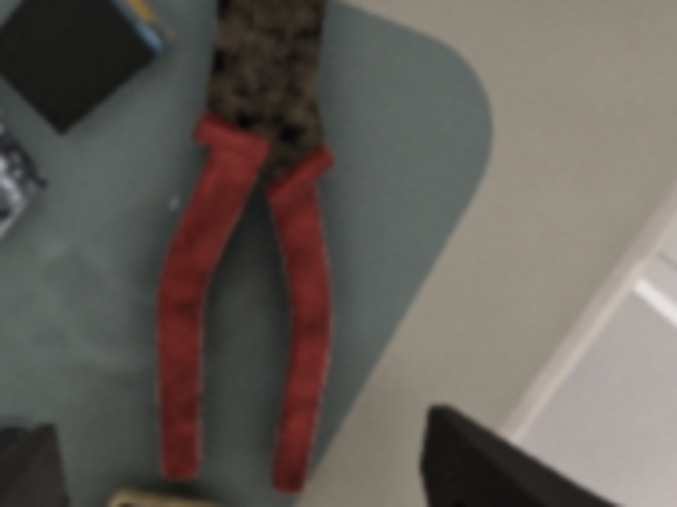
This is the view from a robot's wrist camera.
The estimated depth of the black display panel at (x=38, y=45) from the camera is 15.2 cm.
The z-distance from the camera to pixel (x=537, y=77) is 18.5 cm.
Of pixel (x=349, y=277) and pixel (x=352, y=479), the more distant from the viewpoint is pixel (x=352, y=479).
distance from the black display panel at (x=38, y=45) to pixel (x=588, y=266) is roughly 16.1 cm
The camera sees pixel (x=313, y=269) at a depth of 18.2 cm.
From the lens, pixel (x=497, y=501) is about 8.9 cm away.
